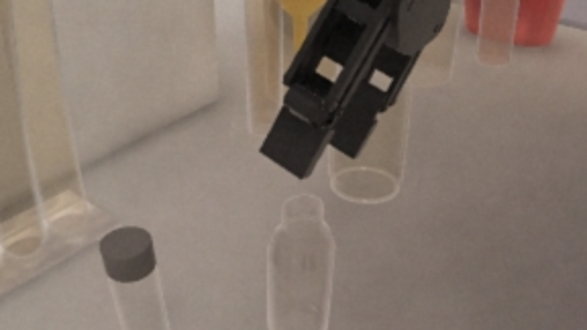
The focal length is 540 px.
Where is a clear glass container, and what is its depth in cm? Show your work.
Pixel: (292, 298)
Edges: (267, 269), (333, 269)
Size in the image = 333 - 267 = 66 px
True size ≈ 3.0 cm
Distance = focal length × true size / size in the image = 540 × 3.0 / 66 = 24.5 cm
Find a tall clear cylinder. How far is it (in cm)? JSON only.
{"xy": [257, 5], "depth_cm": 40.2}
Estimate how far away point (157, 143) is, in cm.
44.9
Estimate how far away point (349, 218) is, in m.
0.350
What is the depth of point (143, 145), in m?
0.446
